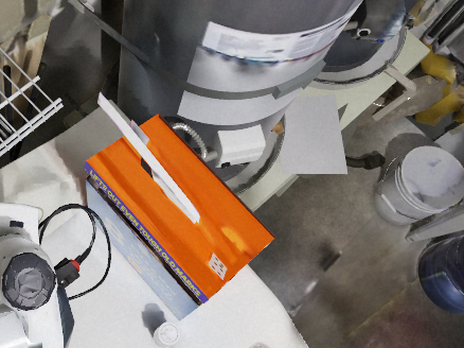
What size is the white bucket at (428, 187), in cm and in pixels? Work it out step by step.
True size ~ 33.5 cm
Edge pixels: (377, 209), (459, 162)
Size in pixels = sqrt((459 - 377)**2 + (209 - 162)**2) = 95 px
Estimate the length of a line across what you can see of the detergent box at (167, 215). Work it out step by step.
True size ~ 28.4 cm
Edge pixels: (105, 148), (229, 280)
Size in pixels = sqrt((229 - 105)**2 + (280 - 148)**2) = 181 px
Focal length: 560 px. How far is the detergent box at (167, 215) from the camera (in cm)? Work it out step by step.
Distance = focal length * true size / size in pixels = 560 * 28.4 / 181 = 87.9 cm
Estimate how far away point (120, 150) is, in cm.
91.3
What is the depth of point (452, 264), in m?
1.936
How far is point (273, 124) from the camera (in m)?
1.455
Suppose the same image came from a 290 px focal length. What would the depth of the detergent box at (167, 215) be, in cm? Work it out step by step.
Distance = focal length * true size / size in pixels = 290 * 28.4 / 181 = 45.5 cm
